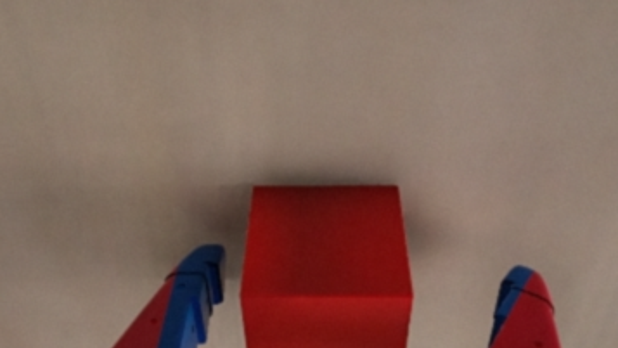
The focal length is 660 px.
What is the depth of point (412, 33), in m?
0.116
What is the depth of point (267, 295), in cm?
11.6
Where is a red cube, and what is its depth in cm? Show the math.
Position in the image: (340, 255)
Opposite edges: (241, 289), (413, 289)
Apparent size = 413 − 241 = 172 px
Physical size ≈ 3.0 cm
Distance = focal length × physical size / apparent size = 660 × 3.0 / 172 = 11.5 cm
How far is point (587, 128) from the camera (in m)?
0.129
